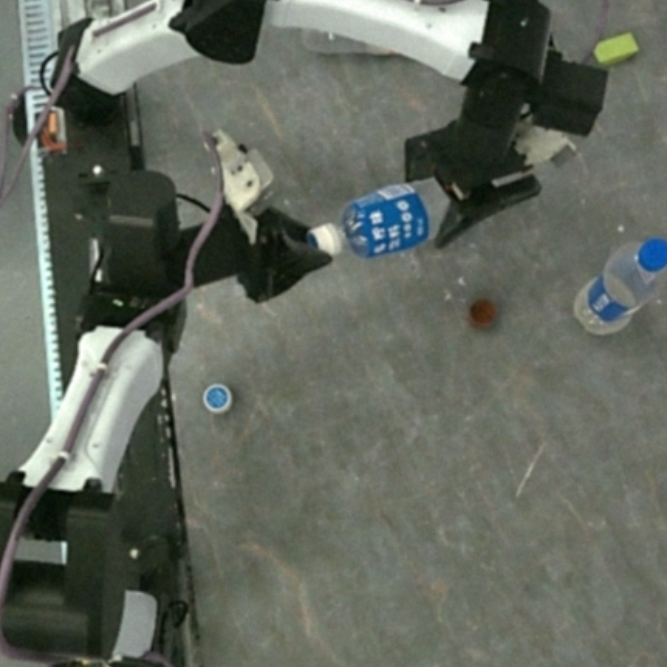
Query: Say the depth of the spot at pixel (189, 434). Report lengths in cm. A rough figure will do. Digits only.
Result: 112
Query: How far is it from the clear bottle seen at (403, 209) over to the spot at pixel (633, 562) (cm)? A rough figure will do. Digits only.
Result: 47
Query: Based on this photo, what's the distance between the spot at pixel (189, 434) and the spot at pixel (28, 36) (cm)? A rough figure will do. Digits only.
Result: 53
Query: How far into the scene is the clear bottle seen at (403, 209), counting from the camera (cm)? A rough figure will do. Digits only.
Result: 99
Query: Can you measure the spot at pixel (201, 571) to the spot at pixel (540, 369) (cm)? A rough figure will do. Digits only.
Result: 44
Query: What's the distance to the spot at pixel (663, 302) from the camera position (cm)? A rough figure will do. Digits only.
Result: 115
